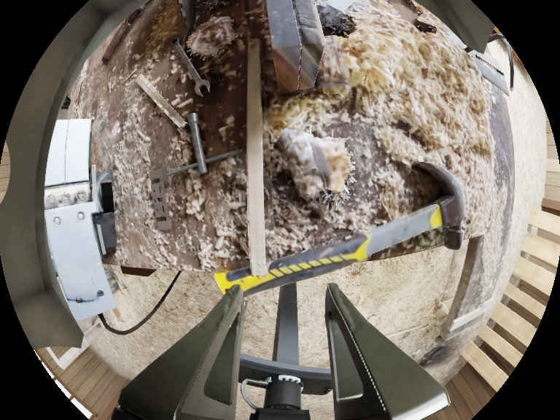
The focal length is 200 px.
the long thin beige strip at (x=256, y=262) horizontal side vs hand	Left.
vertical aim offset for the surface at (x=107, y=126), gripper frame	Up 10.4 centimeters.
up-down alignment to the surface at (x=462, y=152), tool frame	Up 6.7 centimeters.
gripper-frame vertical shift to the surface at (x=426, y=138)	Up 7.3 centimeters.
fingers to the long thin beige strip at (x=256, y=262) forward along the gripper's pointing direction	9.3 centimeters.
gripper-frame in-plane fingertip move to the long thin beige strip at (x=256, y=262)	Left 3.0 centimeters and down 6.9 centimeters.
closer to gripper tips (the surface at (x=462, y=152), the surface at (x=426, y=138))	The surface at (x=426, y=138).
